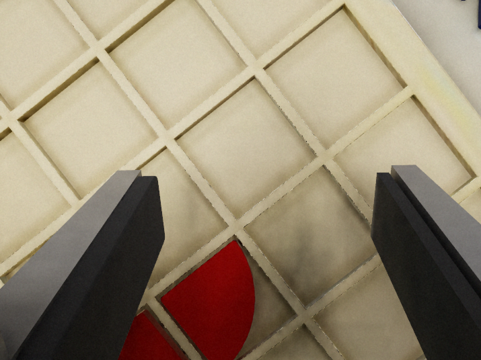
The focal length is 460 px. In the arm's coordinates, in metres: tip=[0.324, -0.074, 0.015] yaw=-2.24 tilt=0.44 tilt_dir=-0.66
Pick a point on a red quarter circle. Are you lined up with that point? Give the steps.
Red quarter circle: at (207, 293)
Going straight down, the gripper lands at: (266, 209)
Error right in the image ≈ -0.016 m
Error up in the image ≈ -0.022 m
Image right, in the arm's axes = (cos(yaw), sin(yaw)) = (cos(-2.24), sin(-2.24)) = (-0.620, -0.784)
Image up, in the arm's axes = (-sin(yaw), cos(yaw)) = (0.784, -0.620)
Move = error right × image right + error up × image up = -0.016 × (-0.620, -0.784) + (-0.022) × (0.784, -0.620) = (-0.007, 0.026) m
Target = tip + move = (0.324, -0.074) + (-0.007, 0.026) = (0.317, -0.048) m
Distance to move = √((-0.007)² + 0.026²) = 0.027 m
Lined up (within 0.02 m)? 0.027 ≥ 0.02, so no
